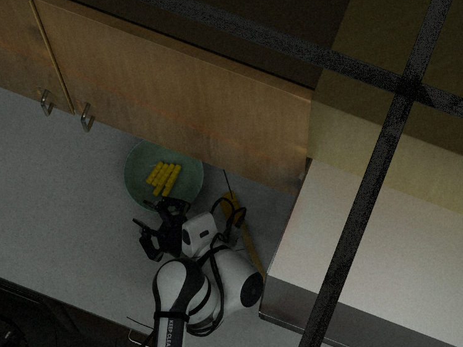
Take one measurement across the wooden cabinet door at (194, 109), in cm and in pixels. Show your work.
Physical size ≈ 44.9 cm
Edges: (55, 57), (306, 151)
Size in pixels = sqrt((306 - 55)^2 + (151 - 57)^2) = 268 px
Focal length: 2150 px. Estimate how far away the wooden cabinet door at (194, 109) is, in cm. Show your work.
Distance from the camera = focal length * physical size / size in pixels = 2150 * 44.9 / 268 = 360.2 cm
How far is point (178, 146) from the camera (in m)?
3.928
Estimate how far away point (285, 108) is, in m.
3.310
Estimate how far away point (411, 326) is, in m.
3.523
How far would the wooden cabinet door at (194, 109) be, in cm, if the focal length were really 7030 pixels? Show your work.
Distance from the camera = focal length * physical size / size in pixels = 7030 * 44.9 / 268 = 1177.8 cm
